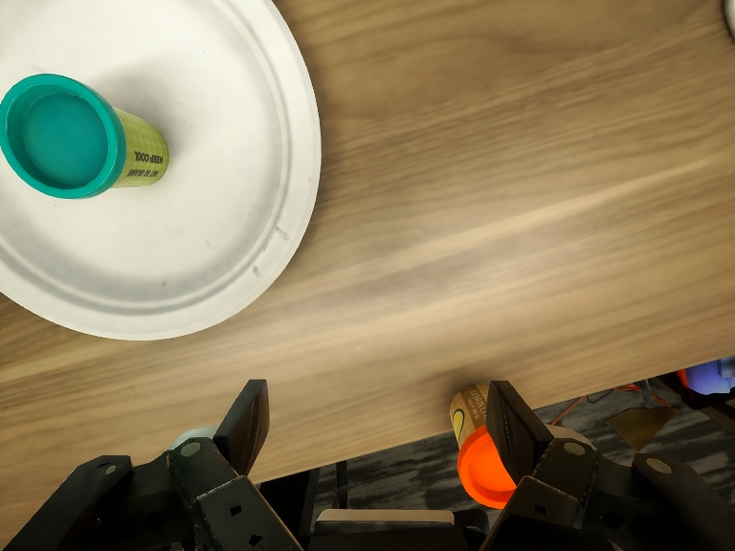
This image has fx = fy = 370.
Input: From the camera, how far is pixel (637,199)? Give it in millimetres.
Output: About 217 mm
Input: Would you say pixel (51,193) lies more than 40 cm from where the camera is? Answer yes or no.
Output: No
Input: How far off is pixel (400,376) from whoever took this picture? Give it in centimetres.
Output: About 24.2 cm
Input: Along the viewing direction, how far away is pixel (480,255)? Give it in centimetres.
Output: About 22.4 cm
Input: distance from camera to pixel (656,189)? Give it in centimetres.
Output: About 21.6 cm
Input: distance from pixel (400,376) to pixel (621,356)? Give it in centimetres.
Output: About 14.5 cm
